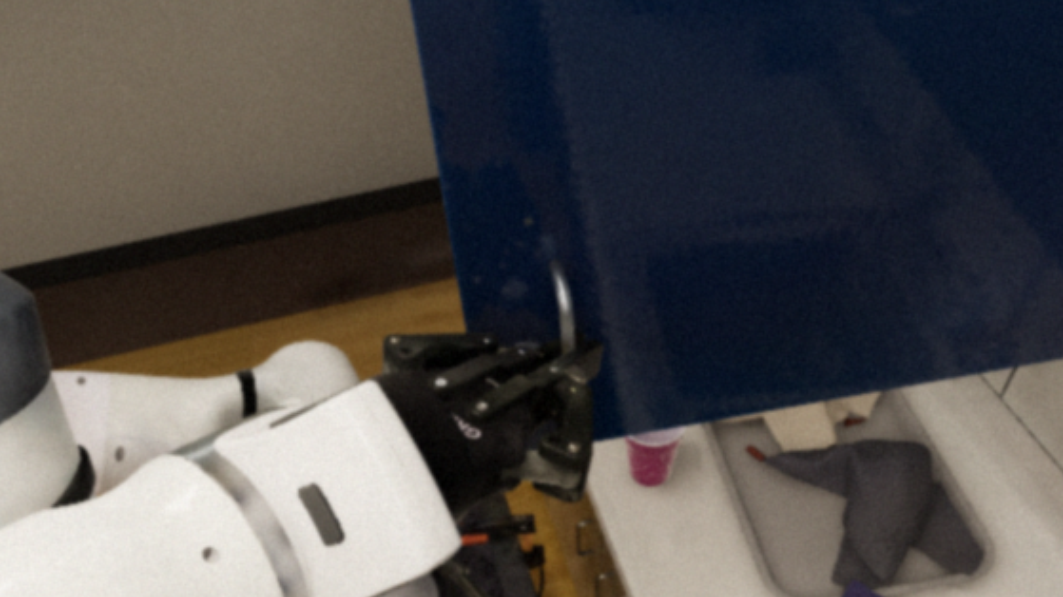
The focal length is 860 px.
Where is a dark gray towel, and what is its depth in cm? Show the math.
Position in the image: (915, 510)
Endpoints: (861, 441), (868, 587)
Apparent size = sqrt((868 - 861)^2 + (587 - 441)^2) = 146 px
Physical size: about 20.2 cm
Depth = focal length * physical size / apparent size = 860 * 20.2 / 146 = 119.0 cm
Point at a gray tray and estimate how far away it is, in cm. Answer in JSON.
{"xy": [771, 510], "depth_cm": 117.8}
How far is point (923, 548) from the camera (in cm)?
111.9
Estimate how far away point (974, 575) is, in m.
1.07
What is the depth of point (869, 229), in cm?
46.2
